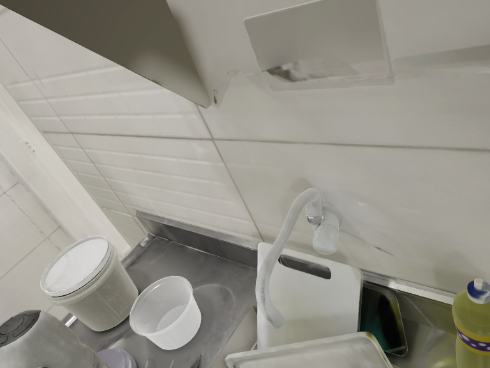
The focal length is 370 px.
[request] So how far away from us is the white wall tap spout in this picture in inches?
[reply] 18.5 inches
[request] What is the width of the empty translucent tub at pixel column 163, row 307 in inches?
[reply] 6.6 inches
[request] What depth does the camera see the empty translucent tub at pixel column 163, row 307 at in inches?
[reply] 37.3 inches
